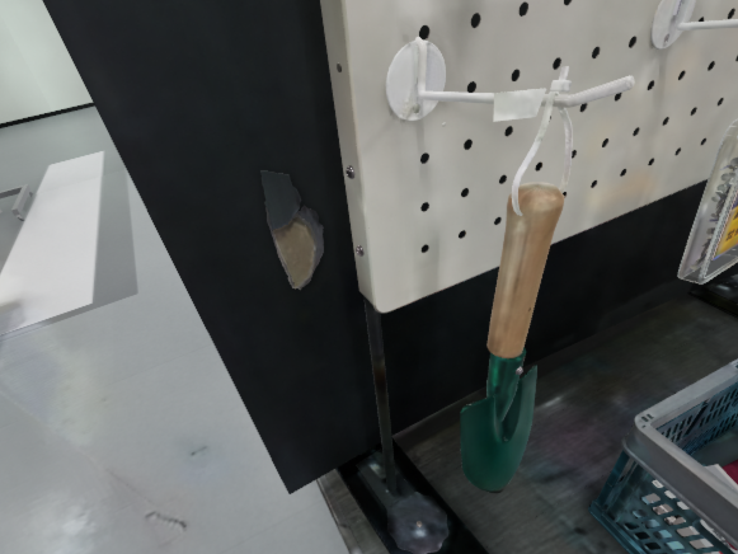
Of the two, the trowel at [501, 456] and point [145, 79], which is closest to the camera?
Point [145, 79]
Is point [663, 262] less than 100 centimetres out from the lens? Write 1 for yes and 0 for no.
1
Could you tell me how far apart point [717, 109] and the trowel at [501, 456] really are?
31.1 centimetres
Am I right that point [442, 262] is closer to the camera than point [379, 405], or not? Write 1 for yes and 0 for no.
1
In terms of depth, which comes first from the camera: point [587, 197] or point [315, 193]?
Point [315, 193]
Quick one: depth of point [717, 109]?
34.5 centimetres
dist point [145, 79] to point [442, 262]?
19.9 centimetres
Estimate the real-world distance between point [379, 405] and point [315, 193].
18.9 centimetres
